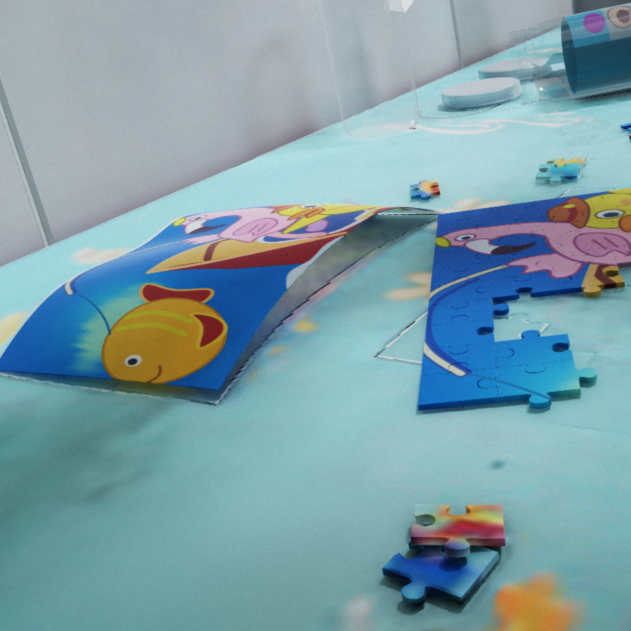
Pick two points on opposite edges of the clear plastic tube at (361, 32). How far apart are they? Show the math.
True size: about 4.7 cm
Endpoints: (326, 39), (405, 24)
Size in the image = sqrt((405 - 326)^2 + (39 - 24)^2) = 80 px
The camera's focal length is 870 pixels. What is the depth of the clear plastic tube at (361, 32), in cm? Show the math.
Distance = focal length * true size / size in the image = 870 * 4.7 / 80 = 51.1 cm
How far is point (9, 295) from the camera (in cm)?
36.9
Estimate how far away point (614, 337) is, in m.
0.238
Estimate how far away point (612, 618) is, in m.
0.146
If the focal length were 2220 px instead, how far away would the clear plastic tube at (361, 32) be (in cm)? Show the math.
Distance = focal length * true size / size in the image = 2220 * 4.7 / 80 = 130.4 cm
